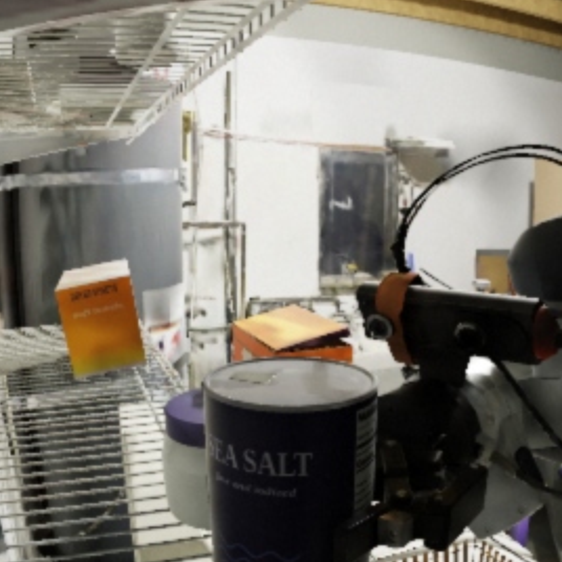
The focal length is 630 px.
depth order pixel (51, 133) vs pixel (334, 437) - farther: pixel (51, 133)
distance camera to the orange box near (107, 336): 82.7 cm
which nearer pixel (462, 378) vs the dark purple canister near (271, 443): the dark purple canister near (271, 443)
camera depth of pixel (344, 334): 117.7 cm
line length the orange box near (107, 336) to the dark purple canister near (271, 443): 60.7 cm
